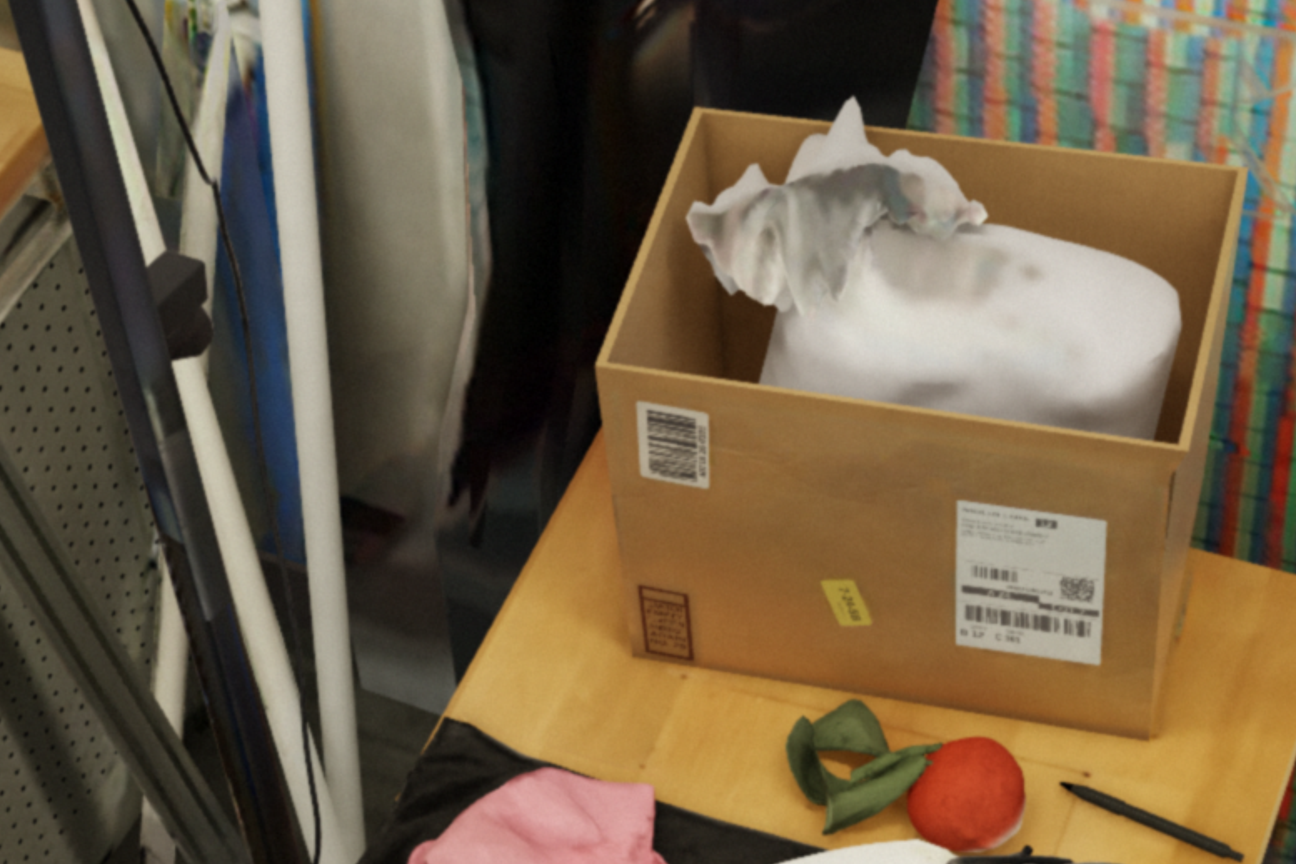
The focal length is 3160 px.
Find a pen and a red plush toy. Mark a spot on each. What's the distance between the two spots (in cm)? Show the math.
Pen: at (1178, 834), depth ≈ 219.6 cm
Red plush toy: at (969, 803), depth ≈ 215.8 cm
Gap across the image ≈ 14.8 cm
Depth gap = 219.6 - 215.8 = 3.8 cm
Distance = √(gap across the image² + depth gap²) = √(14.8² + 3.8²) = 15.3 cm
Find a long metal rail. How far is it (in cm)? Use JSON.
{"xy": [29, 531], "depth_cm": 253.5}
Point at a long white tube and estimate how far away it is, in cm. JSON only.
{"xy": [319, 436], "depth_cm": 268.4}
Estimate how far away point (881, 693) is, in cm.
228.2
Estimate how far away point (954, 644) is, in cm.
222.0
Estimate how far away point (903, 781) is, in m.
2.185
